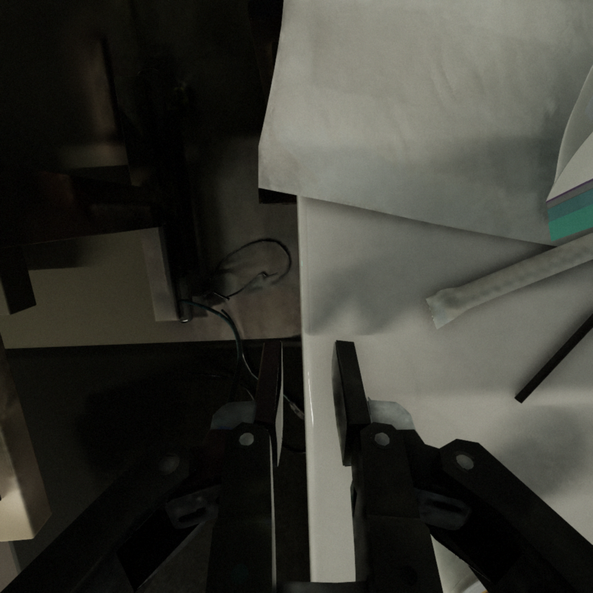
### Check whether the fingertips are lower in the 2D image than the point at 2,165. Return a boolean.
True.

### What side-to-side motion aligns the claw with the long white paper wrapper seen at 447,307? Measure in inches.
2.2 inches right.

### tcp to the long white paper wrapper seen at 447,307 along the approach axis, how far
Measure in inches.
0.8 inches.

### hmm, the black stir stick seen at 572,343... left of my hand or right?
Right.

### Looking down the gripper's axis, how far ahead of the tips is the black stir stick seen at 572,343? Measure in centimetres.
1.4 centimetres.

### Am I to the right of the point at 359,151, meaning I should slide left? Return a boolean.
False

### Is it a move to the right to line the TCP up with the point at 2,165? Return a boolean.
False

